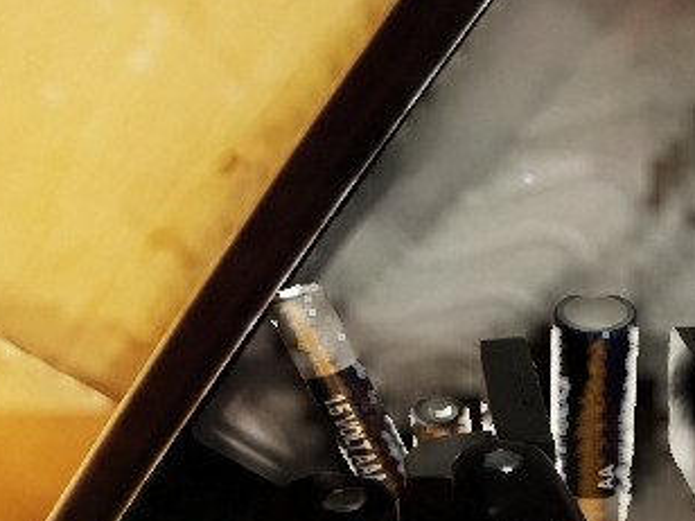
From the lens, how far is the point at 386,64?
114 millimetres

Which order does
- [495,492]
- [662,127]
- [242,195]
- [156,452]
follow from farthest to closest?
1. [242,195]
2. [662,127]
3. [156,452]
4. [495,492]

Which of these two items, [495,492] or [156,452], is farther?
[156,452]

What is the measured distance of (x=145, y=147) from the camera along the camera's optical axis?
0.591 feet

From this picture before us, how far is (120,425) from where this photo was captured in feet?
0.46

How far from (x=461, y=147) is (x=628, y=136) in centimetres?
2.5

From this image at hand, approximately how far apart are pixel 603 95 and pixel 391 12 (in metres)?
0.06

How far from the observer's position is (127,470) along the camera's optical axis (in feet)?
0.47

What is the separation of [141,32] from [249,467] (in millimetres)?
79

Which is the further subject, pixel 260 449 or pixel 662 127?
pixel 260 449

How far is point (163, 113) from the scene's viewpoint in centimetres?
17.6

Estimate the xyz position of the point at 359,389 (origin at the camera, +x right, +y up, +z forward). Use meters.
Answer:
(0.002, -0.021, 0.180)

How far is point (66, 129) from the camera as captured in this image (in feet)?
0.58

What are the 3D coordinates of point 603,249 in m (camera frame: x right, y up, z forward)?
(0.041, 0.002, 0.171)

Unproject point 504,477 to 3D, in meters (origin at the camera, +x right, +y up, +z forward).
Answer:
(0.017, -0.024, 0.121)

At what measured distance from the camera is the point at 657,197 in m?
0.17

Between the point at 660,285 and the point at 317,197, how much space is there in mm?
74

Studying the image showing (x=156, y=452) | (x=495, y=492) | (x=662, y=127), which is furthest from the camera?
(x=662, y=127)

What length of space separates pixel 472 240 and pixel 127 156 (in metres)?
0.06

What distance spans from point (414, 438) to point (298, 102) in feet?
0.19

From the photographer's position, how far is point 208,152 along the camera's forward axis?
0.592 ft

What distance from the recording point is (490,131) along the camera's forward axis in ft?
0.54

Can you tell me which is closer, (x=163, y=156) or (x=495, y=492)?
(x=495, y=492)
